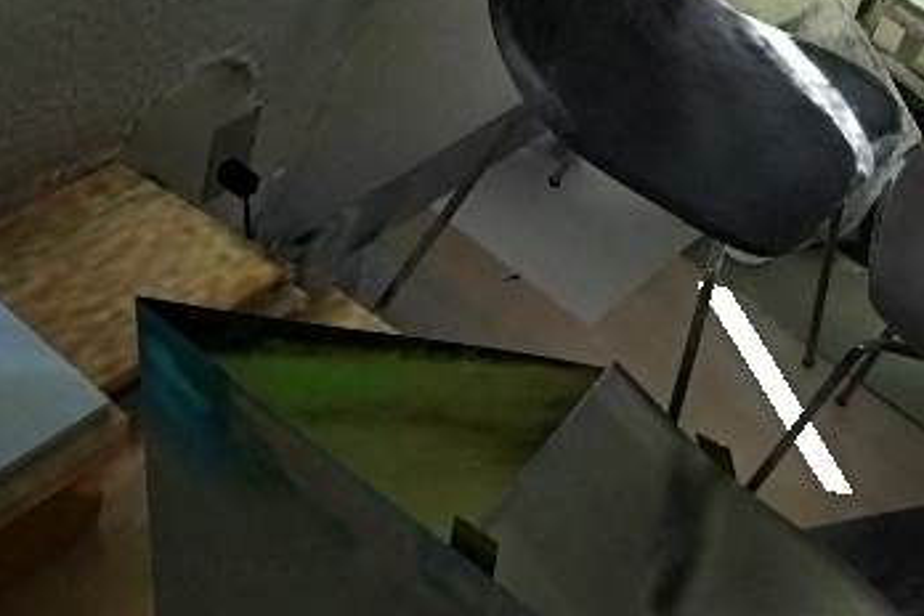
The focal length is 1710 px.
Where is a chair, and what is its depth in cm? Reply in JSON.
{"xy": [789, 134], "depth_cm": 207.2}
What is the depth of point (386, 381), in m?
1.022
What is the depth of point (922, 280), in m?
1.759
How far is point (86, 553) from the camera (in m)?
1.382
